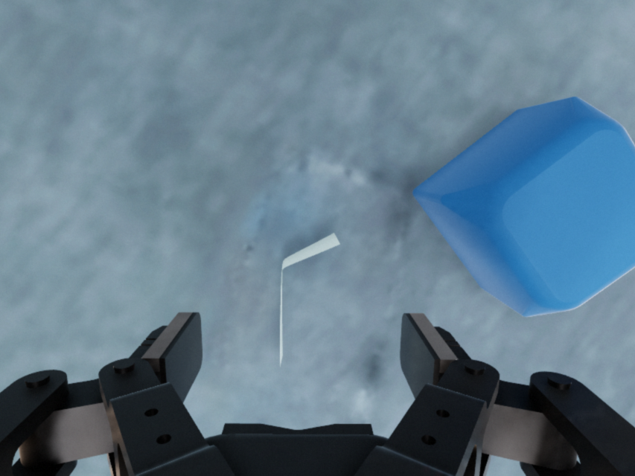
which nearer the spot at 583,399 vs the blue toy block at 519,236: spot at 583,399
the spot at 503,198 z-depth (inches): 5
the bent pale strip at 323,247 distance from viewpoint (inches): 7
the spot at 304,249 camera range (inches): 8
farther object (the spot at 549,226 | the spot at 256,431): spot at 549,226
